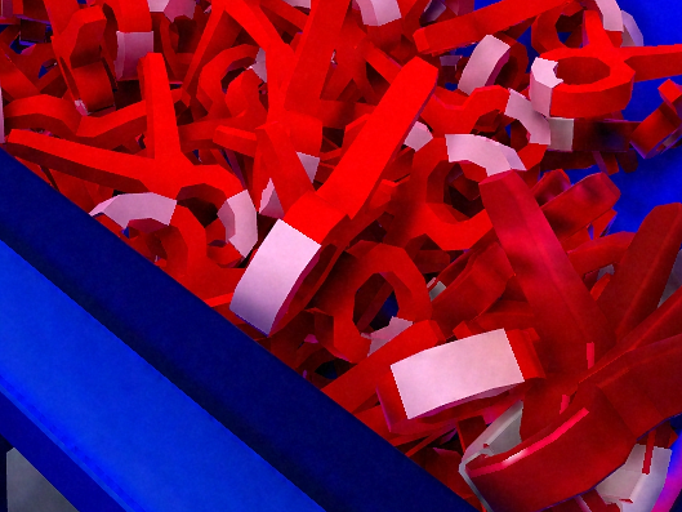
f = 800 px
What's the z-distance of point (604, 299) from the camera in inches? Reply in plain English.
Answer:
Looks like 7.5 inches.
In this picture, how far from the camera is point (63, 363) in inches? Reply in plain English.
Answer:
I'd estimate 9.5 inches.
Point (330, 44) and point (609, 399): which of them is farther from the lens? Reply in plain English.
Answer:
Point (330, 44) is deeper.
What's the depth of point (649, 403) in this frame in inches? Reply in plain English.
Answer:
Somewhere near 6.2 inches.
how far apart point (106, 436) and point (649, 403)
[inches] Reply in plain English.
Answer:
Somewhere around 6.7 inches.
